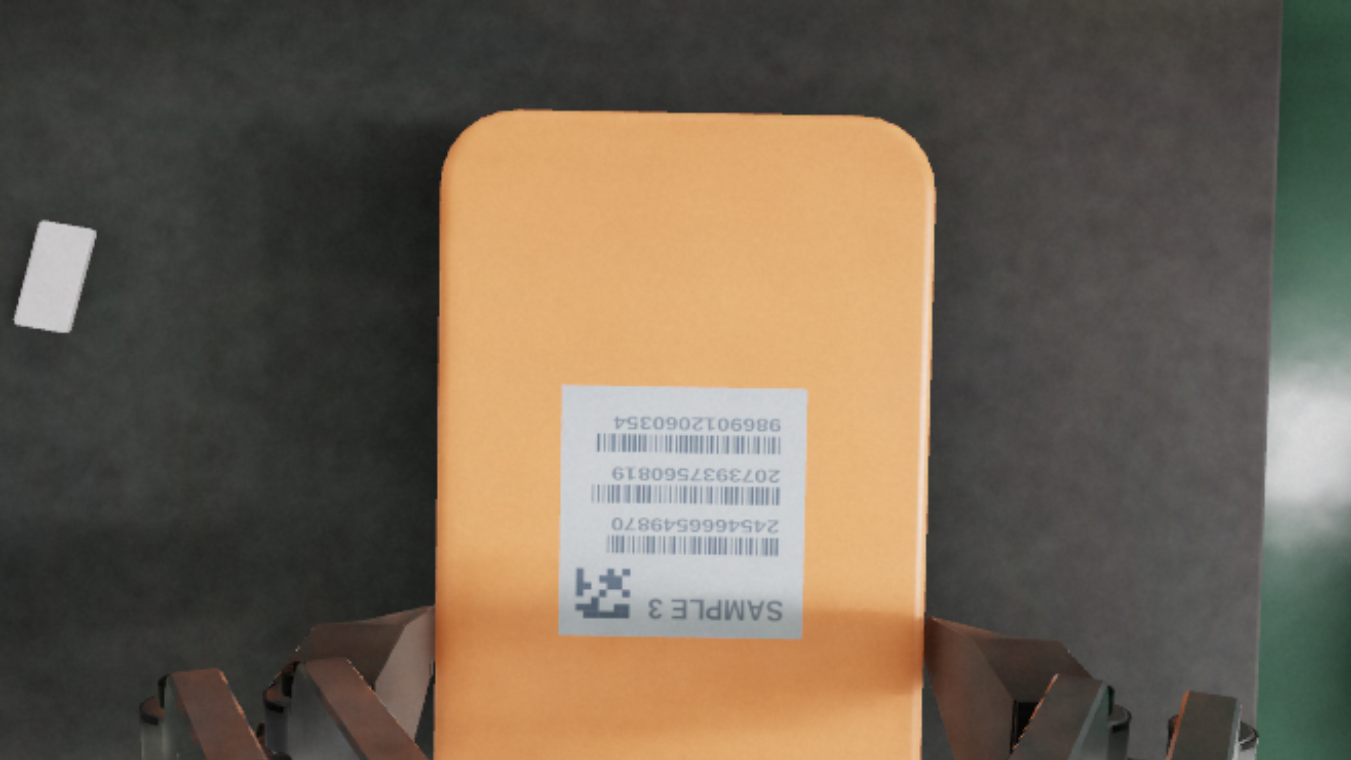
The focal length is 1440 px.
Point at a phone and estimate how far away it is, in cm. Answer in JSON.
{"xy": [616, 282], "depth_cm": 22.2}
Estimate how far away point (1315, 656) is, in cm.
30.7
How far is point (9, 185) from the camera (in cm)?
26.1
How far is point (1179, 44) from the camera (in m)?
0.259
